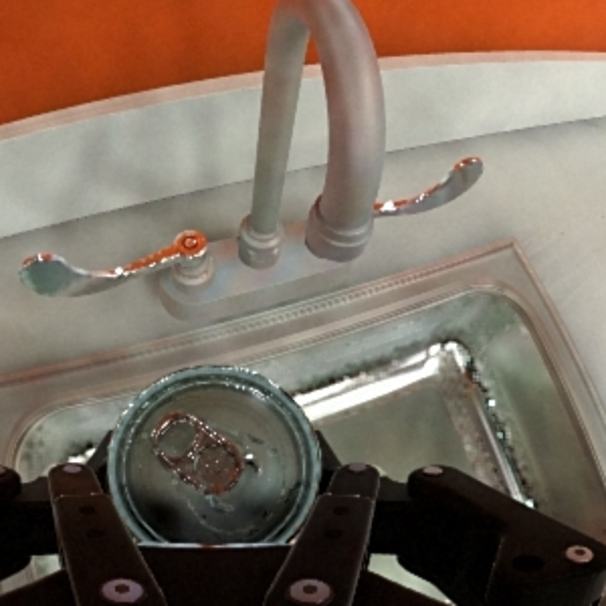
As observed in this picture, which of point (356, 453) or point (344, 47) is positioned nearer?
point (344, 47)

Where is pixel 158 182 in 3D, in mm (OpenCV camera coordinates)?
(-115, -96, 356)

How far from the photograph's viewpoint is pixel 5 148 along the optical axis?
0.853ft

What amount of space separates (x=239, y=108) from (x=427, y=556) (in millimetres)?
305

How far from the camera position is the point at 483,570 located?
0.09 m

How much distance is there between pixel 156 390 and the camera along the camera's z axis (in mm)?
118

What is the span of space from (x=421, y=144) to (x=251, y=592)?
451 millimetres

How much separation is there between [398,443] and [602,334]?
0.712 feet

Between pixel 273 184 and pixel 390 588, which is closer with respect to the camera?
pixel 390 588

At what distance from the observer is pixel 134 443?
0.11 meters

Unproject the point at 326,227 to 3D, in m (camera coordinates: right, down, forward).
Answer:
(0.008, -0.025, 0.158)

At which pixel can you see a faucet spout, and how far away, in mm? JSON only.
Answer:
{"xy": [362, 97], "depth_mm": 126}

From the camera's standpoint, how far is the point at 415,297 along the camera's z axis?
369 mm

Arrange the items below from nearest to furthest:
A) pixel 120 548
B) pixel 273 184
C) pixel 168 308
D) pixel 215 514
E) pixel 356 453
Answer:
pixel 120 548
pixel 215 514
pixel 273 184
pixel 168 308
pixel 356 453

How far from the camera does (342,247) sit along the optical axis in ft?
0.53

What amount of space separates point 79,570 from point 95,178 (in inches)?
12.71

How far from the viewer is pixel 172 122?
306 mm

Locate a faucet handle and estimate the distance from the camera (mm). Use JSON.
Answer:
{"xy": [71, 279], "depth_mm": 244}

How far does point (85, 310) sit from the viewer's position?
321 mm
